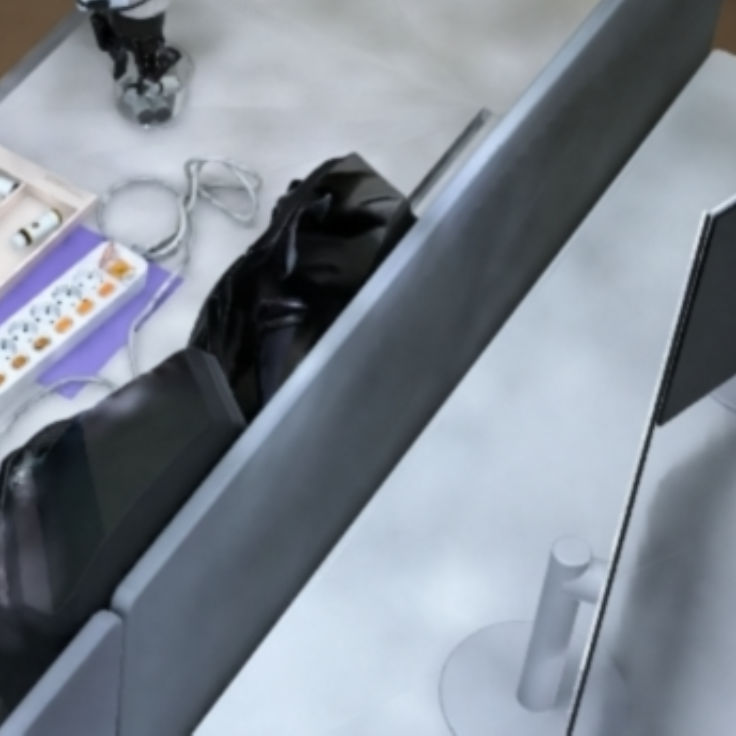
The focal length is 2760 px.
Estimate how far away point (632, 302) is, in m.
3.627
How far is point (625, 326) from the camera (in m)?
3.597
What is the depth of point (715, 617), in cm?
326.7
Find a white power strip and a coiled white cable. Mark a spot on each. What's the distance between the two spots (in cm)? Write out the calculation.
White power strip: at (3, 364), depth ≈ 345.4 cm
Coiled white cable: at (193, 189), depth ≈ 371.0 cm
Offset in the image plane ≈ 33.3 cm
Depth offset = 371.0 − 345.4 = 25.6 cm
Total distance = √(offset in the image plane² + depth offset²) = √(33.3² + 25.6²) = 42.0 cm
